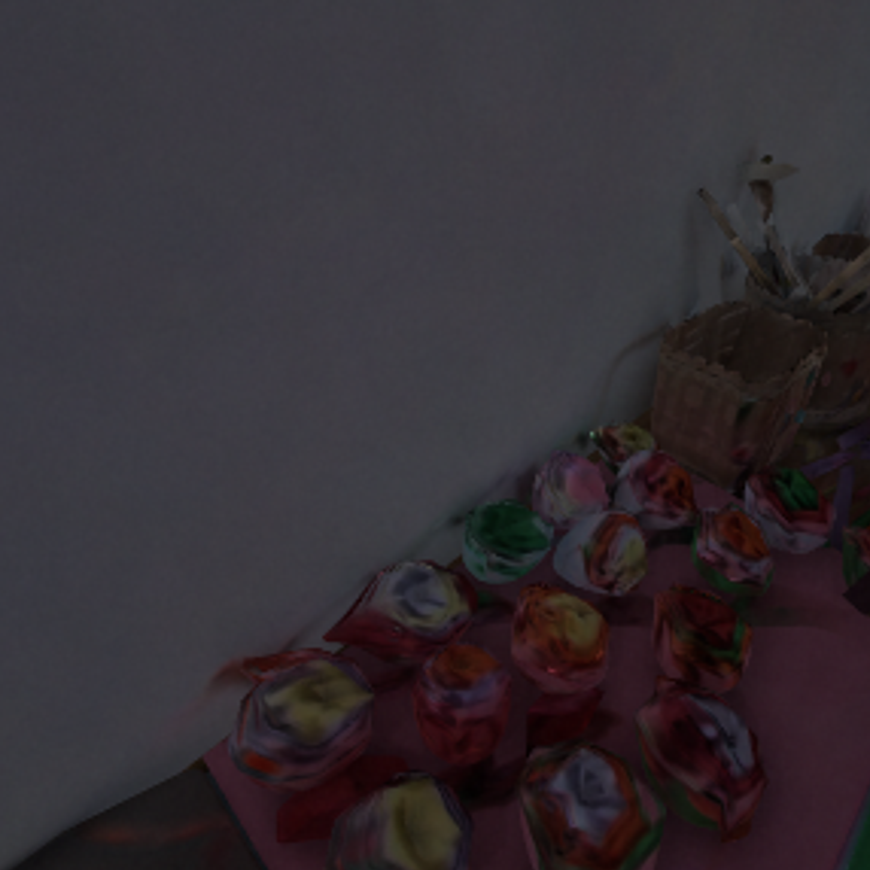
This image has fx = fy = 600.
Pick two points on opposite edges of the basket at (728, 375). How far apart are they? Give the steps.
Physical span ≈ 13.5 cm
Edges: (698, 477), (758, 304)
Apparent span = √((758 - 698)² + (477 - 304)²) = 183 px
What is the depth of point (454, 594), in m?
0.284
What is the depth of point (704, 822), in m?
0.220
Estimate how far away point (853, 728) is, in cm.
26.4
